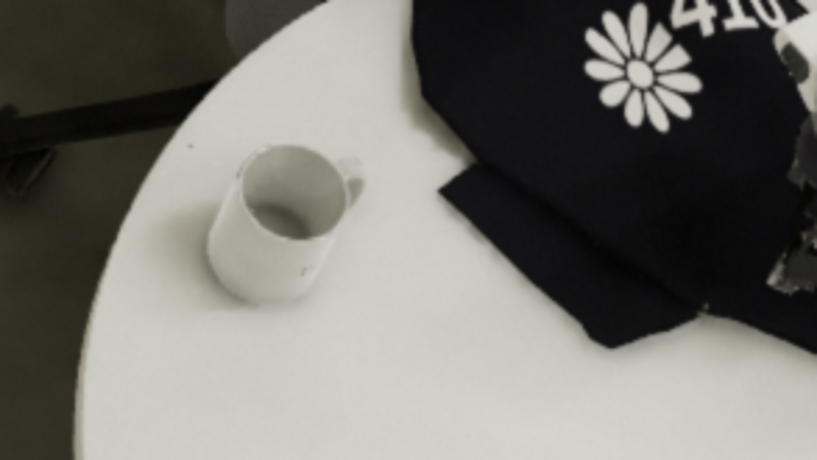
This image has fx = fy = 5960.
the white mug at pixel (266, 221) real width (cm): 8
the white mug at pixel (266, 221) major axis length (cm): 12
